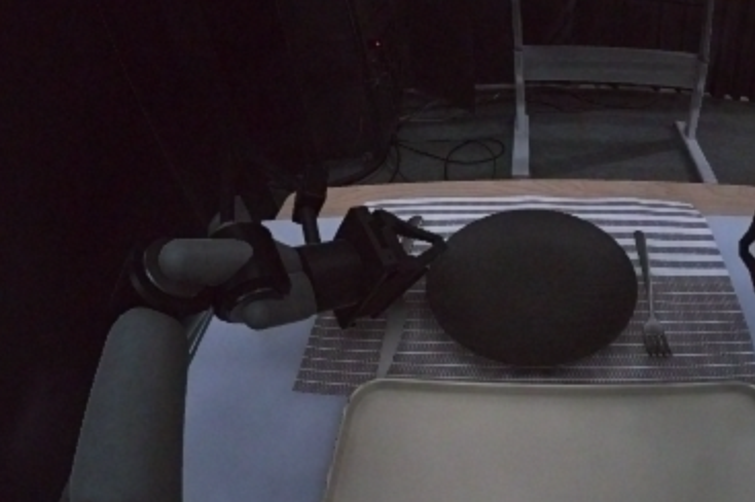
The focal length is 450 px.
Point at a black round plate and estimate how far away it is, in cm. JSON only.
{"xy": [554, 309], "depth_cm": 42.5}
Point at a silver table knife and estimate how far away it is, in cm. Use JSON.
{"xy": [396, 321], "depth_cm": 44.5}
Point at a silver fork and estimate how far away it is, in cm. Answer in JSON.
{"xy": [653, 328], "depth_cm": 40.2}
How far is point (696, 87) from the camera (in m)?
1.516
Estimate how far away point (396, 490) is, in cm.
32.9
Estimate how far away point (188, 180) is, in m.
1.545
